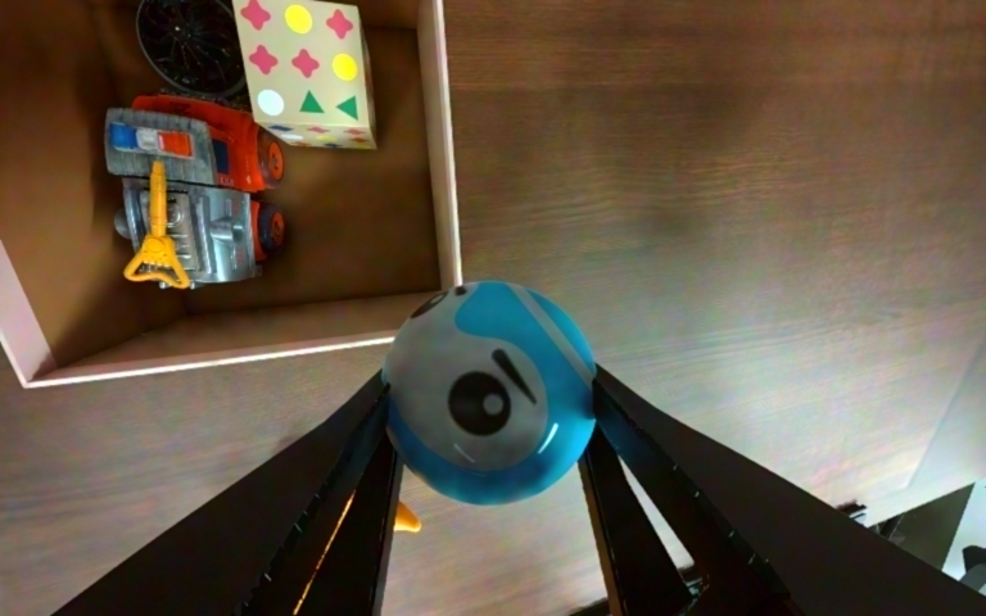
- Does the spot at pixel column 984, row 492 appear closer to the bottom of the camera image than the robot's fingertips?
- Yes.
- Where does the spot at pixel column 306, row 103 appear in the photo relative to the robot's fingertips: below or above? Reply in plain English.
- The spot at pixel column 306, row 103 appears above the robot's fingertips in the photo.
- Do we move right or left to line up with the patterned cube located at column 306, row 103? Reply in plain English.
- From the hand's current position, the patterned cube located at column 306, row 103 is to the left.
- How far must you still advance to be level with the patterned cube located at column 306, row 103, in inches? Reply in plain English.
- Along the gripper's pointing direction, the patterned cube located at column 306, row 103 lies ahead of the fingertips by 5.1 in.
